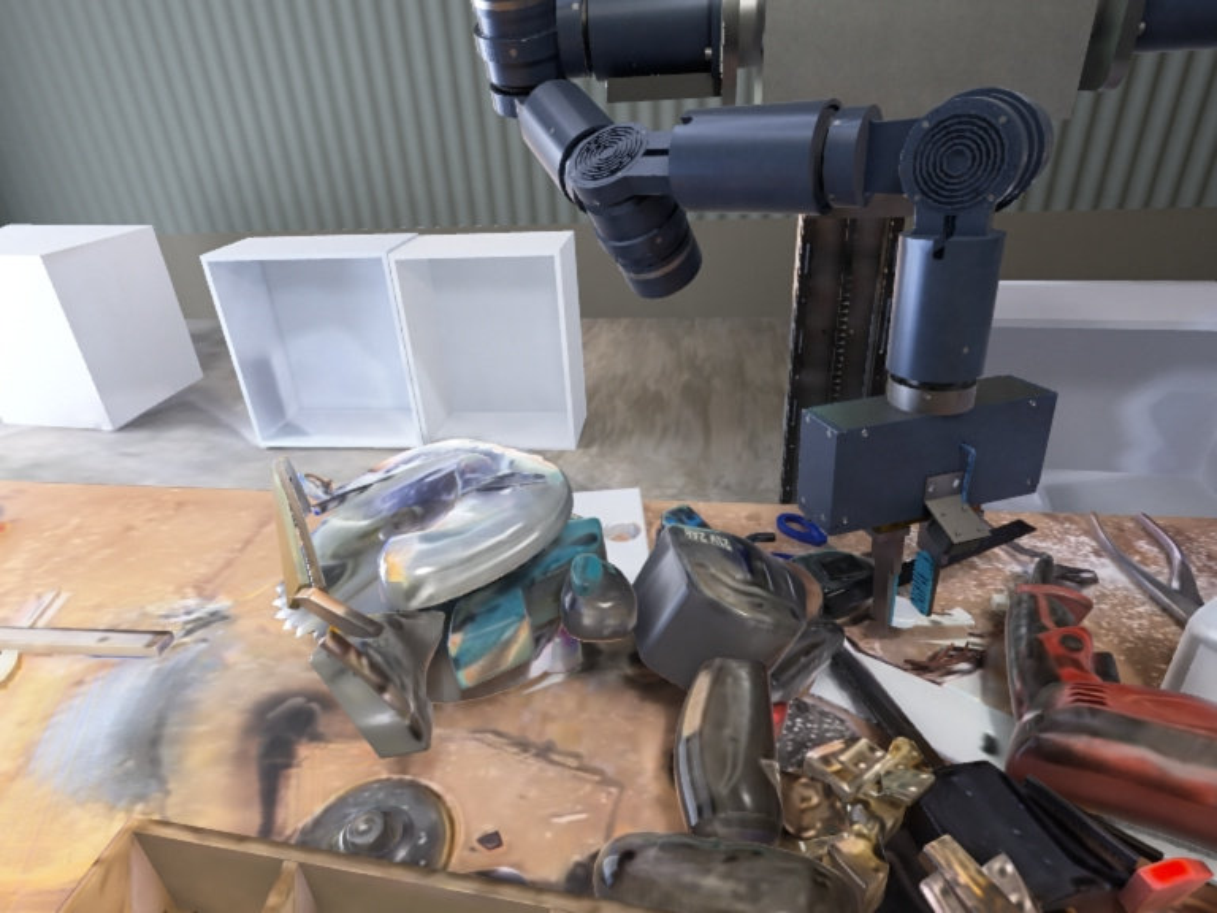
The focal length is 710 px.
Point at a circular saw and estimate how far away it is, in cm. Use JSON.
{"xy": [396, 599], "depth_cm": 38.3}
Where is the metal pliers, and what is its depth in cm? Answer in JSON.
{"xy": [1186, 593], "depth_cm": 57.4}
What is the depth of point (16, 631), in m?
0.60
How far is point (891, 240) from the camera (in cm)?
97.7
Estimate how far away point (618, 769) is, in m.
0.46
